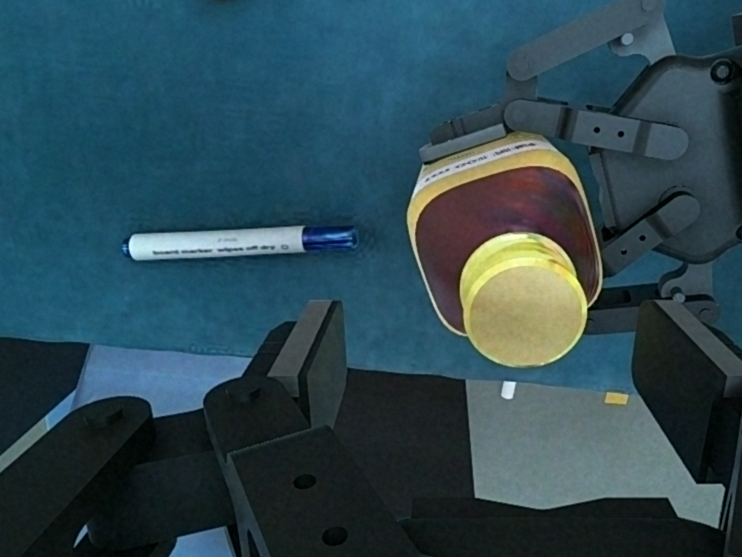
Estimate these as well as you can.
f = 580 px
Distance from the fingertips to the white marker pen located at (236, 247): 269 mm.
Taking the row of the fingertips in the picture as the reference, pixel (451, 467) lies below it.
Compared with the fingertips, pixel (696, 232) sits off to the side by 92 mm right.
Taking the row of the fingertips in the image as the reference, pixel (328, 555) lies below it.
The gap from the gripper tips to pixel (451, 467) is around 445 mm.
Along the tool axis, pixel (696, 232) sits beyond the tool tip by 104 mm.
